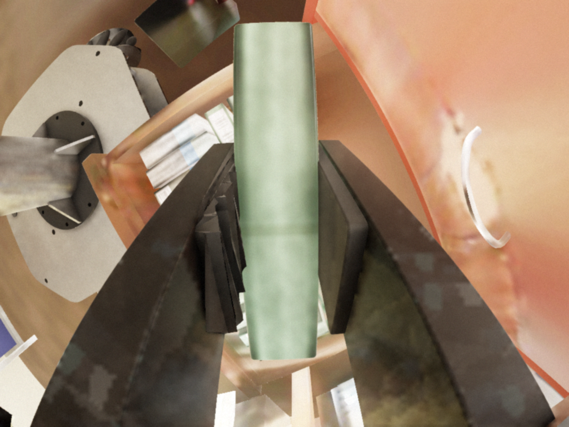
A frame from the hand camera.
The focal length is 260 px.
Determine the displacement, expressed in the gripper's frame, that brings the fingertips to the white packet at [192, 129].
7.6 cm left; 1.1 cm down; 16.0 cm forward
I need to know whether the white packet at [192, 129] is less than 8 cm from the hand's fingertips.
no
